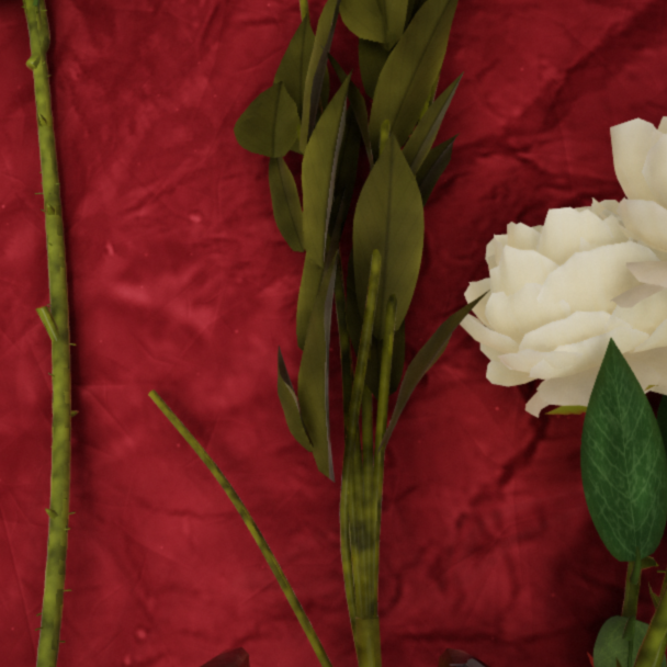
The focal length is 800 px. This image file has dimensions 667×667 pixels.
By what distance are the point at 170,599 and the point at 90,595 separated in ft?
0.071

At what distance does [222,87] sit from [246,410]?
9.2cm

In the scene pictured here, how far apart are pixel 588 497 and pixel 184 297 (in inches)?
4.64

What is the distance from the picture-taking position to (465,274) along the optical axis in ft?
0.694

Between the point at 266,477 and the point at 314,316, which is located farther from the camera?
the point at 266,477

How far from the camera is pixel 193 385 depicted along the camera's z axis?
0.214 metres

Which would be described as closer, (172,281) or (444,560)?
(444,560)

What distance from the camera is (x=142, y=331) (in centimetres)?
21.8

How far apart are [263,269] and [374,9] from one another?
0.071 metres

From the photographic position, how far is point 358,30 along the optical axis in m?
0.192

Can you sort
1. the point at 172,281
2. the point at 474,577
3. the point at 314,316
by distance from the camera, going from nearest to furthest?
the point at 314,316
the point at 474,577
the point at 172,281

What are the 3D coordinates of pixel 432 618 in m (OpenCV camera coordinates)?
(0.025, 0.070, 0.198)

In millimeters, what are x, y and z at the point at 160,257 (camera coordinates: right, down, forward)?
(-48, -21, 221)

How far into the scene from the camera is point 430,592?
0.200 meters

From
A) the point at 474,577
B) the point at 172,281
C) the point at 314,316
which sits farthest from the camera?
the point at 172,281

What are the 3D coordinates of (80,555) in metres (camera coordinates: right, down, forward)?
(-0.066, 0.058, 0.210)

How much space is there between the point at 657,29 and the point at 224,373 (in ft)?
0.484

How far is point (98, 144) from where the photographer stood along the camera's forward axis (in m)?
0.229

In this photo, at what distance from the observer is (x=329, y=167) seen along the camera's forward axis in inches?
7.21

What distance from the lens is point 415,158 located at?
0.582 feet

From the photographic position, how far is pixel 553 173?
0.693 feet

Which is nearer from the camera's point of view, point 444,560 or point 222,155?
point 444,560

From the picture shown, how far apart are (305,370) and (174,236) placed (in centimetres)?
6.8
